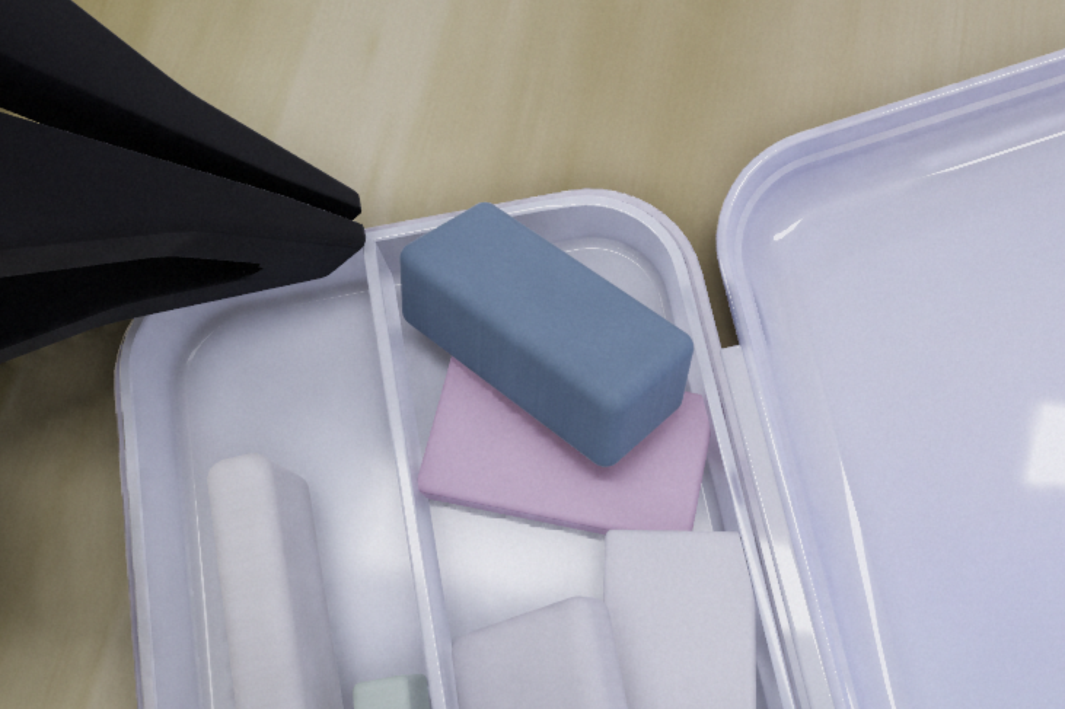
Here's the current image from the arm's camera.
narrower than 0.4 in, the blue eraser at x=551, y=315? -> Nope.
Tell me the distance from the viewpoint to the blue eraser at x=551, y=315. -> 6.1 in.
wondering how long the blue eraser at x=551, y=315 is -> 1.8 in or so.
